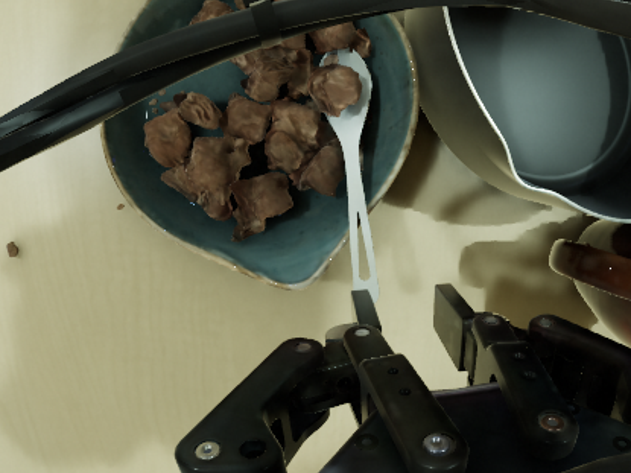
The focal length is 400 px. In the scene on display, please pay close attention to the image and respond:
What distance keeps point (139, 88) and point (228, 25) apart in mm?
20

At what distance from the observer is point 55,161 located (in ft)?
0.816

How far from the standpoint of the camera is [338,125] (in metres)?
0.223

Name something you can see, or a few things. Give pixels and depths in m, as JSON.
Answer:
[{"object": "spoon", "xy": [356, 201], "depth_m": 0.216}]

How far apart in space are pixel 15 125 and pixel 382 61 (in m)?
0.205

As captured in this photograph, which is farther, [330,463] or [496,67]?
[496,67]

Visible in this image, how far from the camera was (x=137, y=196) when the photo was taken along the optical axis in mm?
223

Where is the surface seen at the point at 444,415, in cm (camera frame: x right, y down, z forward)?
(2.6, 3.6, 7.3)

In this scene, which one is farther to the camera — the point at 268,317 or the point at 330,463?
the point at 268,317

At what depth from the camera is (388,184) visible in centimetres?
21.8

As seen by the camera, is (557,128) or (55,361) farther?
(55,361)

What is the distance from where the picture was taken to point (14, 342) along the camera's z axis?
27.4 cm

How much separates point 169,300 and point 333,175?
14.2 cm

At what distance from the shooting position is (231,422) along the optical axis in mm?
84

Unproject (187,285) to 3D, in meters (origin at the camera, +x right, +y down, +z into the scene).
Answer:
(-0.087, 0.032, 0.264)

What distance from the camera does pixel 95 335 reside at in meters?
0.272

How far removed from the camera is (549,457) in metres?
0.061

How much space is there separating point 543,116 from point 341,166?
0.486ft
